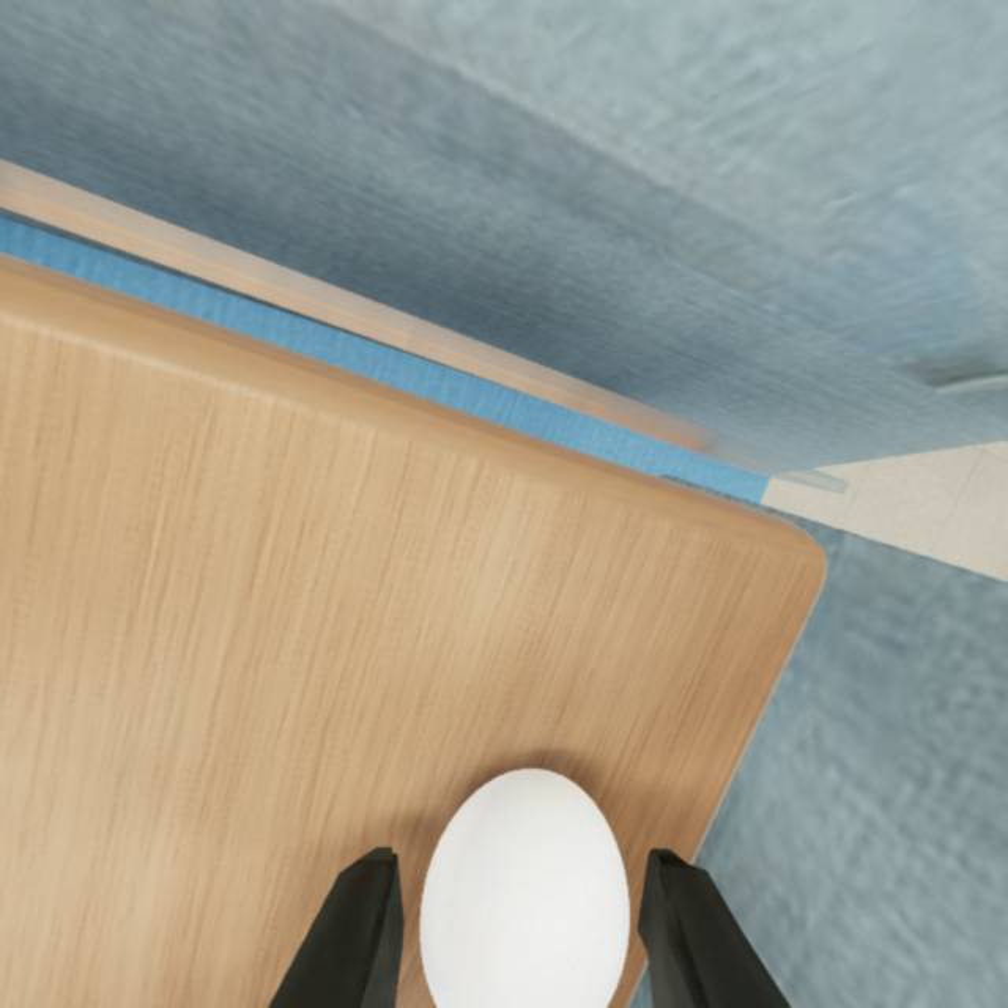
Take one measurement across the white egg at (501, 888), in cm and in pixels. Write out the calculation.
True size ≈ 4.0 cm
Endpoints: (424, 888), (628, 888)
Apparent size = 628 − 424 = 204 px
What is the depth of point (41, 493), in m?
0.076
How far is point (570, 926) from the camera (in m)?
0.078
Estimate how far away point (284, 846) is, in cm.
10.3
